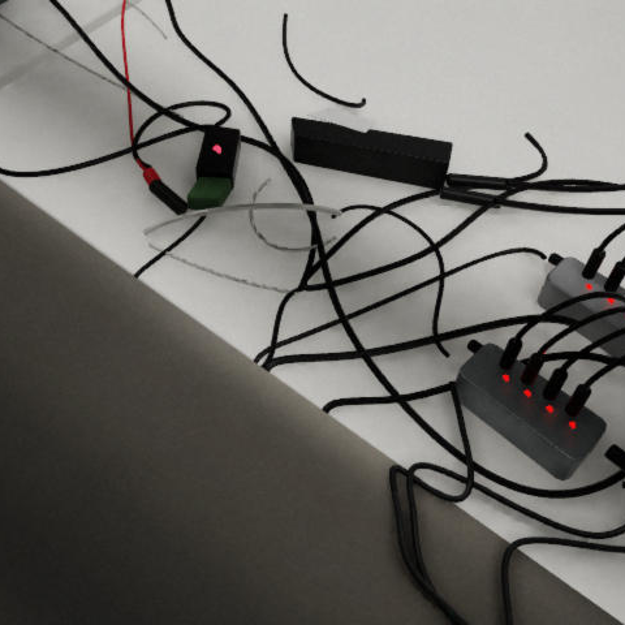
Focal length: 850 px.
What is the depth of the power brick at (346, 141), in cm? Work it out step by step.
True size ≈ 12.5 cm
Endpoints: (290, 130), (449, 162)
Apparent size = √((449 − 290)² + (162 − 130)²) = 162 px
Distance from the camera = focal length × true size / apparent size = 850 × 12.5 / 162 = 65.6 cm
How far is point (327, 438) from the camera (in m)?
0.533
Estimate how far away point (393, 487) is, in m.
0.509
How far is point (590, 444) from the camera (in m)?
0.508
